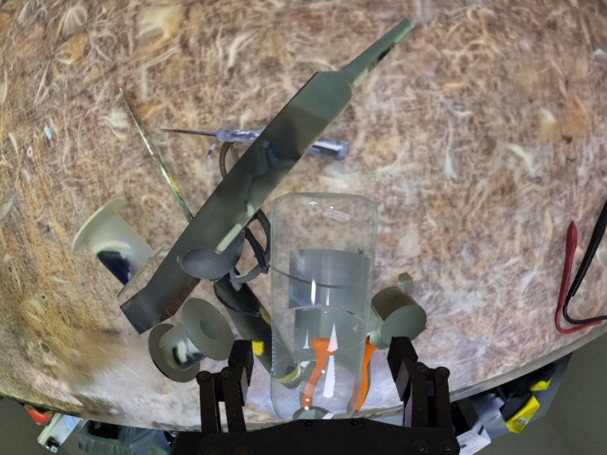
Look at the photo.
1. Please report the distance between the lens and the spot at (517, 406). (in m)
approx. 0.826m
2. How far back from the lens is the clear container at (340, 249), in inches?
approx. 5.8in
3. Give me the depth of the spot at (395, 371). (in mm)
approx. 133mm
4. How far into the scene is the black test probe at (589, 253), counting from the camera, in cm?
approx. 21.1cm
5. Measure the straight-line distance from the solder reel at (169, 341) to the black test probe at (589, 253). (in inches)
approx. 15.5in
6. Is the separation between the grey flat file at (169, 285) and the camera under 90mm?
no
